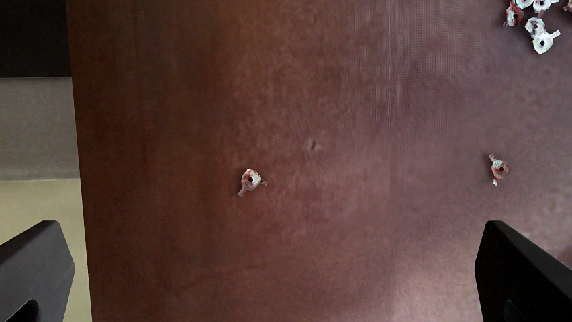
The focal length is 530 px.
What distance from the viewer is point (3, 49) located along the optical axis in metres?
0.657

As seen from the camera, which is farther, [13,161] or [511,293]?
[13,161]

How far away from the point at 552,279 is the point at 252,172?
0.184 meters

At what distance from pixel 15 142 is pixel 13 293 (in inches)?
26.22

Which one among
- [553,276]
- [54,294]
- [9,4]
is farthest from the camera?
[9,4]

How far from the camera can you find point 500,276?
3.72 inches

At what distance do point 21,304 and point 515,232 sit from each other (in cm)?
8.6

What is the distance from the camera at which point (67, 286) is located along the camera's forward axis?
10.8 cm

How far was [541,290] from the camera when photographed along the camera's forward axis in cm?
7.9

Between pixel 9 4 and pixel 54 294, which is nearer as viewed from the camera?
pixel 54 294

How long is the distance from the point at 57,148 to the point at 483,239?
0.671 meters

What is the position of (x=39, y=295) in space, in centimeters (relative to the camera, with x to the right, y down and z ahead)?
(-4.4, 2.4, 9.7)

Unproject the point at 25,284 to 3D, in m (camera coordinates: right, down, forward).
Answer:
(-0.044, 0.021, 0.092)

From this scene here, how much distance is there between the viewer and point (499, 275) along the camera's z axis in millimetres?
95

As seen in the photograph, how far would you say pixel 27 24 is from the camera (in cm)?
65.4

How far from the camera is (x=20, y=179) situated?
70.8 cm

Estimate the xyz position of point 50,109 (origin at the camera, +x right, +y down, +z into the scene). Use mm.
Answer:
(-296, -65, 678)

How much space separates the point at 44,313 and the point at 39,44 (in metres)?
0.640

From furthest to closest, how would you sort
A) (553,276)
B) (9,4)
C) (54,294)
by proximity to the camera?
(9,4), (54,294), (553,276)

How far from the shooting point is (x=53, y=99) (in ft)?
2.220

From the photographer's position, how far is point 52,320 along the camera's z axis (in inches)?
3.99

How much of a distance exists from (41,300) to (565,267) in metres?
0.089

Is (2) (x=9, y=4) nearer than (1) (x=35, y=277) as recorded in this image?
No
